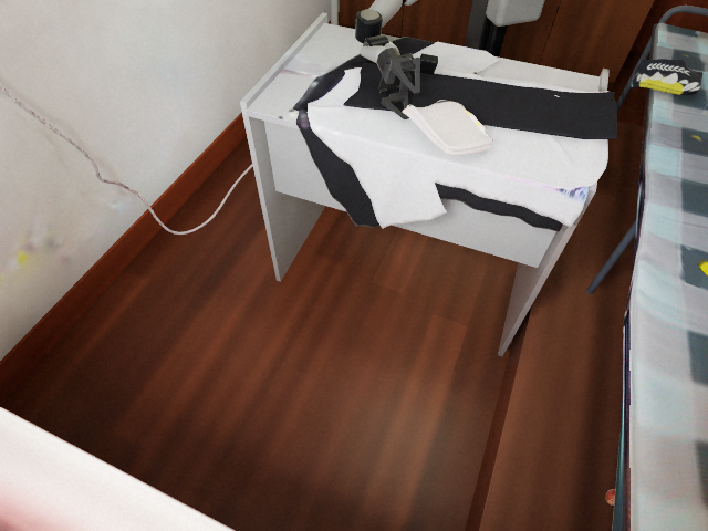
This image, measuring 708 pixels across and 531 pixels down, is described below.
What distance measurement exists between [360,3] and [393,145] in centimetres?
199.3

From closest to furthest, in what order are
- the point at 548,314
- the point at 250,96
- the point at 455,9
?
the point at 250,96, the point at 548,314, the point at 455,9

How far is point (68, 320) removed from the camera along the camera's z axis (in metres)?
1.591

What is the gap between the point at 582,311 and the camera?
4.688ft

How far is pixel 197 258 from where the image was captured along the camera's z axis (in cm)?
180.5

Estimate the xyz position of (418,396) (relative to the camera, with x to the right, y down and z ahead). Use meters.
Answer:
(0.202, 0.410, 1.480)

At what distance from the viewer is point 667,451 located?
771 mm

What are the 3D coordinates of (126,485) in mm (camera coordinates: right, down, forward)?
(-252, 243, 524)

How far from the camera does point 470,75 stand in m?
1.237

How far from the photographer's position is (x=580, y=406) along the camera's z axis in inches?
49.16

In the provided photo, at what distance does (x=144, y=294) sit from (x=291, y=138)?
85.3cm

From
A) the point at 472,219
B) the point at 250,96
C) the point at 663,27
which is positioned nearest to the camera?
the point at 250,96

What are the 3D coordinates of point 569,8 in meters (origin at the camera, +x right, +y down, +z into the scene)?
(1.033, -1.234, 2.273)

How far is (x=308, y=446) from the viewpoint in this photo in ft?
4.541

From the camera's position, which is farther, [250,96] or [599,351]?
[599,351]

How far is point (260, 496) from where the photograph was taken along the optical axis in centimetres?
130.2

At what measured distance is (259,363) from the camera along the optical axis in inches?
60.75

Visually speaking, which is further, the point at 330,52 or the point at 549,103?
the point at 330,52

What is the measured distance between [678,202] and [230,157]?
1.726m

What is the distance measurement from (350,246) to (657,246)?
1063 millimetres

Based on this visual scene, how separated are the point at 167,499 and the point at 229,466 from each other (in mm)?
903

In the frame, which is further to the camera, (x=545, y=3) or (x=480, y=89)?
(x=545, y=3)

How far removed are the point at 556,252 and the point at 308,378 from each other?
83.5 cm
